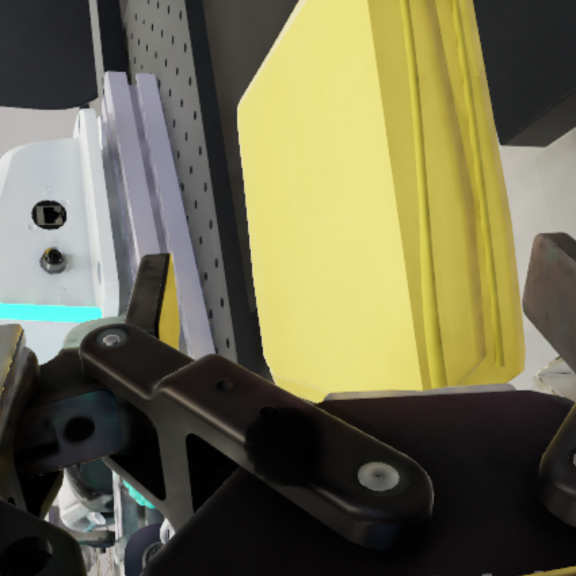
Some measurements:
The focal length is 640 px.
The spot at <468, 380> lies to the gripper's right.
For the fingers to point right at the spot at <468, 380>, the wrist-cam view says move down.
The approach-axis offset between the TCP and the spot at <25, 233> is twenty-five centimetres.
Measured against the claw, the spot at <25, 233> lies left.
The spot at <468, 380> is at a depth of twenty-two centimetres.
